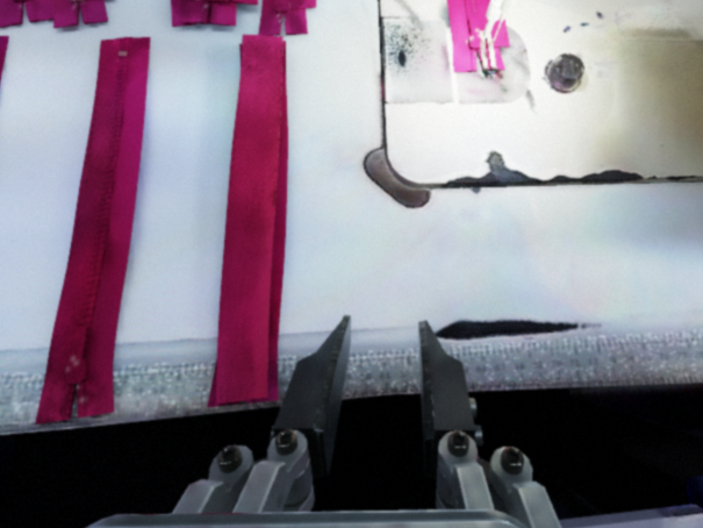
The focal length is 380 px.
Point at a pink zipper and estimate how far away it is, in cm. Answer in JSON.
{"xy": [122, 59], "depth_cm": 23.3}
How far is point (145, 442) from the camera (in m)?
0.83
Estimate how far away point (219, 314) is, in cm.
19.1
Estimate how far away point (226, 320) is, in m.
0.19
